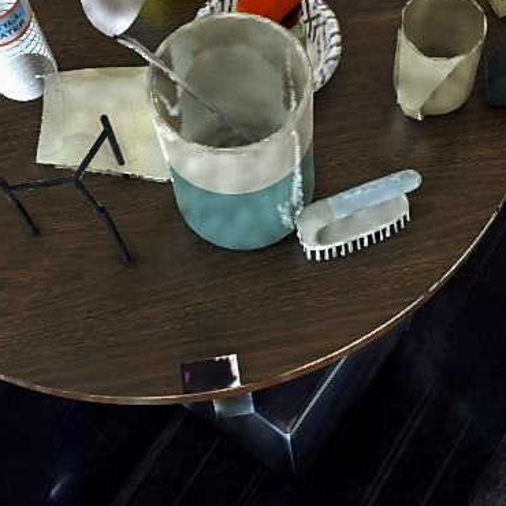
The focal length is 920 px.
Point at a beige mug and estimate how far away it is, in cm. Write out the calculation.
Position in the image: (428, 33)
Edge pixels: (396, 49), (479, 60)
Size in pixels = √((479 - 396)² + (60 - 49)²) = 84 px
True size ≈ 7.6 cm
Depth = focal length × true size / size in pixels = 920 × 7.6 / 84 = 83.2 cm
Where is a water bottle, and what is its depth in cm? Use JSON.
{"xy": [0, 26], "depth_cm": 82.1}
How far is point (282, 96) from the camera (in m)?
0.814
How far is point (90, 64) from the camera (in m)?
0.952
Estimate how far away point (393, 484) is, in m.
1.736
